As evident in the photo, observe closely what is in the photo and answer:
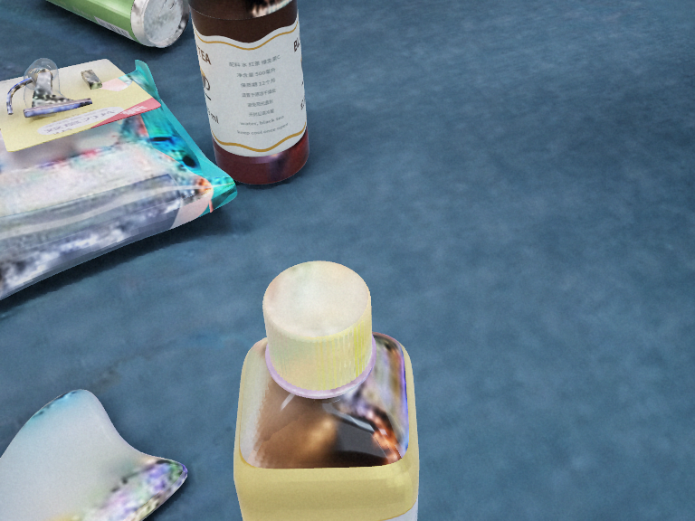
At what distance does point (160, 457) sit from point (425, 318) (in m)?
0.165

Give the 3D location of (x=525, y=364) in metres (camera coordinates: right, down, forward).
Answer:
(0.096, 0.057, 0.504)

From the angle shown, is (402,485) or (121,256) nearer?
(402,485)

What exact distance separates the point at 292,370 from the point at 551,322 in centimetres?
29.4

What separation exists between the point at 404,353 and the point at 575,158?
0.362m

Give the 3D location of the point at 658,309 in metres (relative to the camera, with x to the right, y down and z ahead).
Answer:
(0.176, 0.028, 0.529)

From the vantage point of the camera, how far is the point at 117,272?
563mm

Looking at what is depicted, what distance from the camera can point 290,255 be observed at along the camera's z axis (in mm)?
570

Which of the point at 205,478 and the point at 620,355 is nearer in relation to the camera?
the point at 205,478

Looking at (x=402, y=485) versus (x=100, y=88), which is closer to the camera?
(x=402, y=485)

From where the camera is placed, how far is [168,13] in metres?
0.723

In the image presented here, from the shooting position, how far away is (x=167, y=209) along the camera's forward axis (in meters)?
0.560

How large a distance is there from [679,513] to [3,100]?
507 mm

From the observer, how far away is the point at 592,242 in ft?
1.866

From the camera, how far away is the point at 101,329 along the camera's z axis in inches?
20.86

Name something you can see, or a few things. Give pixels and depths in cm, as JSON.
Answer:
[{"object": "yellow razor card pack", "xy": [40, 100], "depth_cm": 59.6}]

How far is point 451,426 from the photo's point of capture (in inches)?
18.79

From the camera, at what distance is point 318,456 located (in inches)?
10.71
